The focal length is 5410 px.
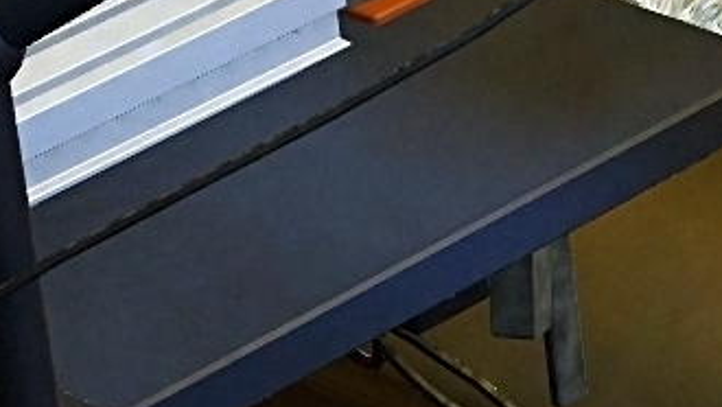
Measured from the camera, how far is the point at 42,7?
5.668 ft

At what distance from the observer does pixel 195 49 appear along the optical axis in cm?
204.9

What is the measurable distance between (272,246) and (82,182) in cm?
10.1

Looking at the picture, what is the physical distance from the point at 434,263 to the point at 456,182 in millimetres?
52

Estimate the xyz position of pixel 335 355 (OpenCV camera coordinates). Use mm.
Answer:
(-9, 54, 1921)

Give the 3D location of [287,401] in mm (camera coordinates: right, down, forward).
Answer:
(-37, 101, 2763)

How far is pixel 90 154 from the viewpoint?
6.673 ft

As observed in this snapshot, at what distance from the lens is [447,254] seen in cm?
194.7

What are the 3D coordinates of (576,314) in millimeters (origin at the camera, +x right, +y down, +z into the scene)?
(90, 46, 2263)

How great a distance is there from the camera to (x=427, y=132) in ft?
6.65

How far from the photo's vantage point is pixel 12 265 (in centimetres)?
177.5

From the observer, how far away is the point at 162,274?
1.95 metres

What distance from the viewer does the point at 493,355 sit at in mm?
2635

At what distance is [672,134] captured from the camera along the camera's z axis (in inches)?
79.26
